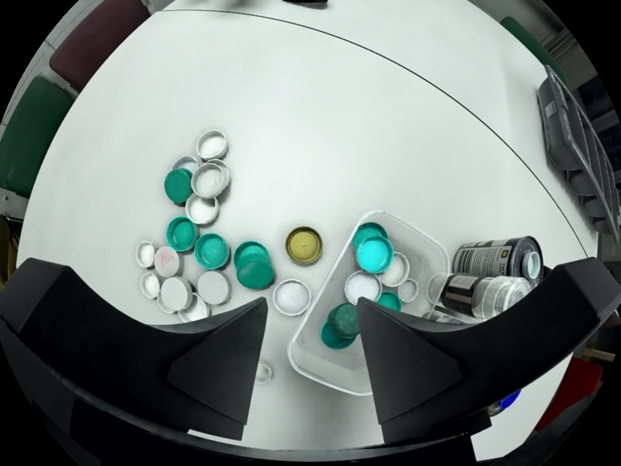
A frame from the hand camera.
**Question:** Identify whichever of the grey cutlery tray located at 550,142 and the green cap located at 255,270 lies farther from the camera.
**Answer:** The grey cutlery tray is deeper.

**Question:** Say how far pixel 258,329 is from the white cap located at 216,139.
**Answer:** My estimate is 247 mm.

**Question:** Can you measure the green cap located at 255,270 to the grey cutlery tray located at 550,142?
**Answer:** Looks like 661 mm.

